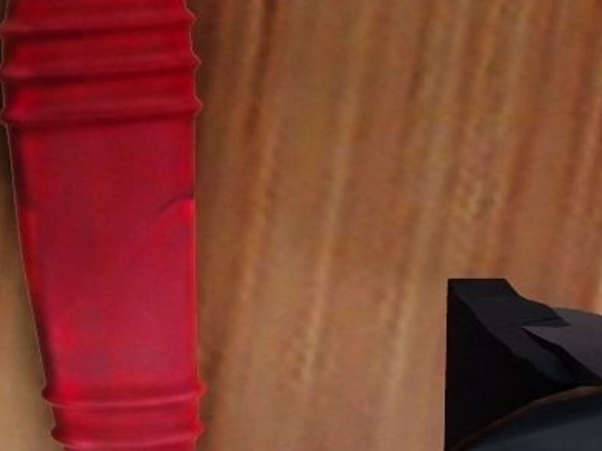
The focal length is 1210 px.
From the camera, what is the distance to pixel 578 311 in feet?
0.382

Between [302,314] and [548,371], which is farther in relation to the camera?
[302,314]

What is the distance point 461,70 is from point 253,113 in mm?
26

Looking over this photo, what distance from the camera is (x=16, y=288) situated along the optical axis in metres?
0.157

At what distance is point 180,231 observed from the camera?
141 mm

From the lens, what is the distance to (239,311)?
6.15 inches

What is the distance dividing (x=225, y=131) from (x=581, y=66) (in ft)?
0.146

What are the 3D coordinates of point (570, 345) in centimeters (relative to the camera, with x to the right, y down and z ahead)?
(2.0, 0.9, 9.2)

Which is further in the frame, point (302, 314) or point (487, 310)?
point (302, 314)

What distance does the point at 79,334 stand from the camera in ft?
0.467

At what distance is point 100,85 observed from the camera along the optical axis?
138 millimetres

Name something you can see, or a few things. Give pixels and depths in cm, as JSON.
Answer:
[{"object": "toddler fork", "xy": [114, 337], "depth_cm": 14.2}]

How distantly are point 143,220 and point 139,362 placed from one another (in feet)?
0.056

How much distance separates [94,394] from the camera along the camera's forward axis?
144 millimetres

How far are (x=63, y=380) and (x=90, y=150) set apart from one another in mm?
28

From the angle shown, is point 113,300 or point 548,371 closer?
point 548,371

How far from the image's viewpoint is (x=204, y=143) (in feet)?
0.501

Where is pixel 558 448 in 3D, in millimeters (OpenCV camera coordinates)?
(14, 12, 66)
